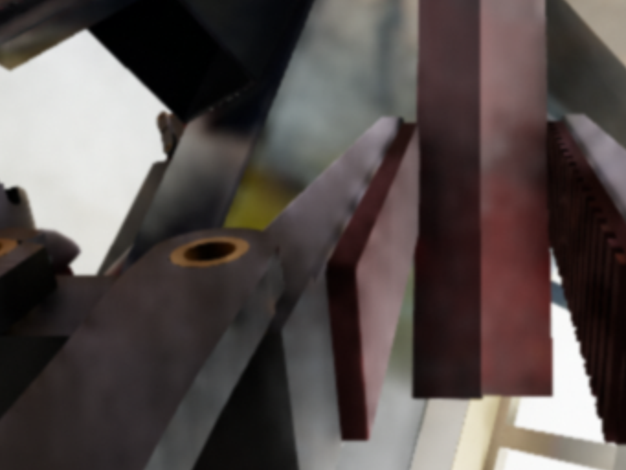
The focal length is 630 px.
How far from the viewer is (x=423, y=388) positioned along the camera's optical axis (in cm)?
11.9

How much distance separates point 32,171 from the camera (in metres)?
1.864

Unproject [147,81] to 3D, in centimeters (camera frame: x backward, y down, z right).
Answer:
(-24.4, -5.6, -5.6)

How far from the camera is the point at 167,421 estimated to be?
3.3cm

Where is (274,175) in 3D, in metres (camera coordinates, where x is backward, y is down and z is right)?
(-0.190, -0.018, -0.009)

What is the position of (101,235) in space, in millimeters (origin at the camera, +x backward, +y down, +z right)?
(-1922, -2, -557)

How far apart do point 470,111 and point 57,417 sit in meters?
0.106

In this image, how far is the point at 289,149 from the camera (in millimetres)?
193

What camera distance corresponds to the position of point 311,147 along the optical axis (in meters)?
0.197

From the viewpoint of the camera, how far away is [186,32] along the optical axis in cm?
25.3

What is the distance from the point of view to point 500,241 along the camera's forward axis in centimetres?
11.8

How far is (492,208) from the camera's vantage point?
119 mm

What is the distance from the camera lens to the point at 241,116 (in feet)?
0.685

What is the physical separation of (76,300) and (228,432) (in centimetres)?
1.7
